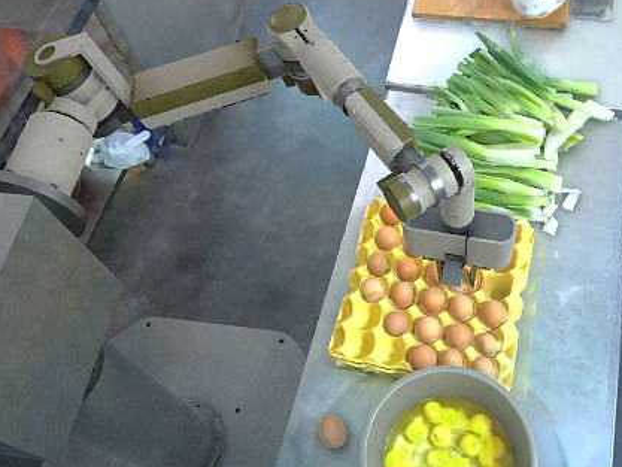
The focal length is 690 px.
1. Which is at a greater distance from the camera, the pale leek stalk located at (576, 123) or the bowl located at (439, 448)?
[A] the pale leek stalk
[B] the bowl
A
2. Would you say the spot at pixel (70, 73) is behind the steel cleaver located at (594, 8), depth-wise, from the camera's view?
[A] Yes
[B] No
B
3. What's the distance from my viewpoint to the yellow egg tray located at (364, 348)?
[A] 1.72 m
[B] 1.15 m
[C] 2.58 m
B
4. So how far away from us is the spot at pixel (79, 187) in this picture?
[A] 4.80 m
[B] 2.19 m
B
5. Need depth of the spot at pixel (422, 54) from the camera.
[A] 2.92 m
[B] 11.74 m
[C] 1.45 m
[D] 5.85 m
C
6. The spot at pixel (284, 361) and the spot at pixel (577, 393): which of them is farther from the lens?
[A] the spot at pixel (577, 393)
[B] the spot at pixel (284, 361)
B
7. What's the range from the camera to the spot at pixel (606, 361)?
[A] 1.08 m
[B] 0.65 m
A
8. Quick check: how far is the spot at pixel (575, 455) from the spot at pixel (79, 187)?
[A] 1.14 m
[B] 1.68 m
B
